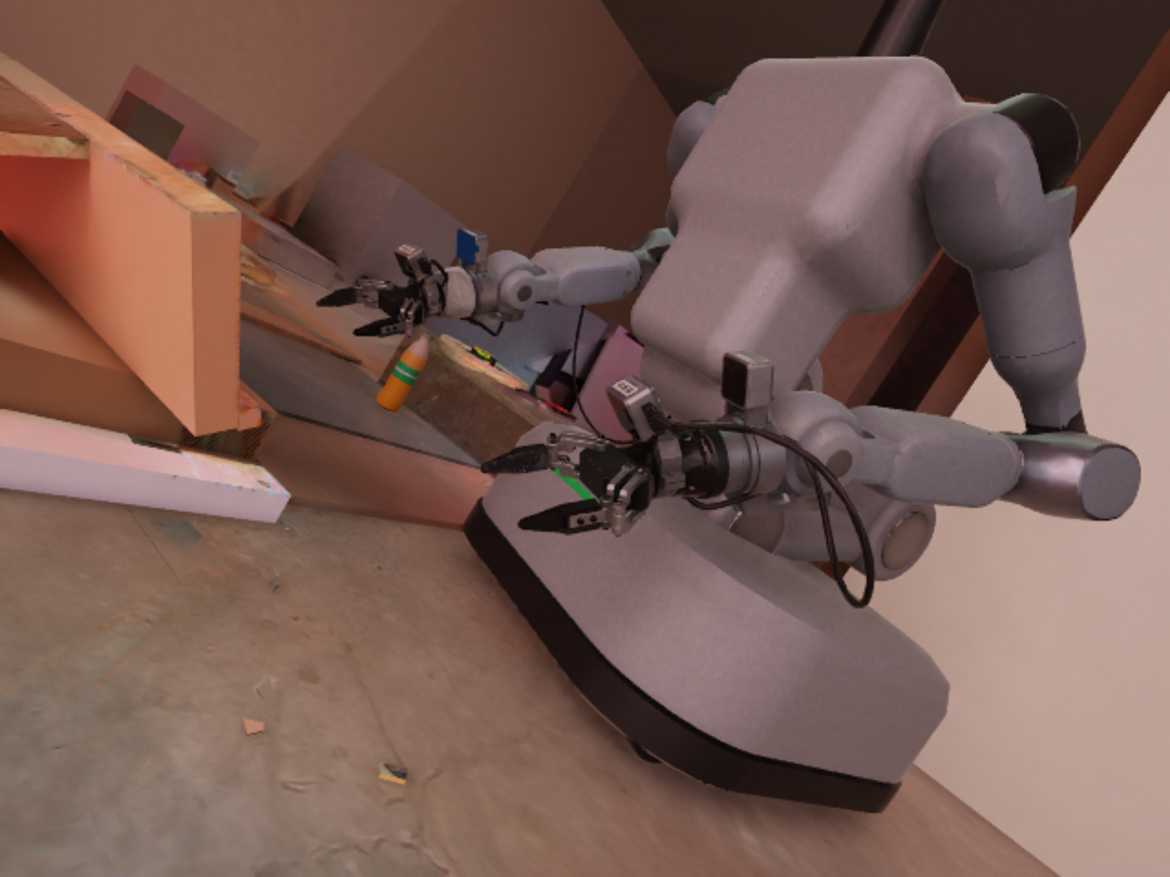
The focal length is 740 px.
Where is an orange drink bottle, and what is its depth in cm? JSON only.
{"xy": [406, 377], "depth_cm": 165.6}
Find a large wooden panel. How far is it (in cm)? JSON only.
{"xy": [106, 236], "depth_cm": 69.8}
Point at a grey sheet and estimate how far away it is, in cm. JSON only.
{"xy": [313, 391], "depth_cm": 143.9}
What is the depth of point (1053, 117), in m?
0.683
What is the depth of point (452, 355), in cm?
182.0
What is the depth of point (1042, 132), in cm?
67.6
